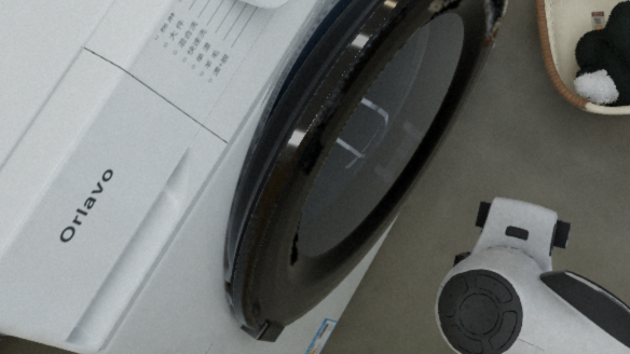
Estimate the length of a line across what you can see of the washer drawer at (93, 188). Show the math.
Actual size ≈ 18.0 cm
Endpoints: (3, 333), (154, 92)
Apparent size = √((154 - 3)² + (333 - 92)²) = 284 px
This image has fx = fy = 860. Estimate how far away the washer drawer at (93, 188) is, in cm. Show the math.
Distance = focal length × actual size / apparent size = 860 × 18.0 / 284 = 54.5 cm
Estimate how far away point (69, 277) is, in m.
0.574
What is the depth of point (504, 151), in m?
1.331
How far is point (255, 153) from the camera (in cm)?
72.3
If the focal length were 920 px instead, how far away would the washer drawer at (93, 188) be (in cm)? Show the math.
Distance = focal length × actual size / apparent size = 920 × 18.0 / 284 = 58.3 cm
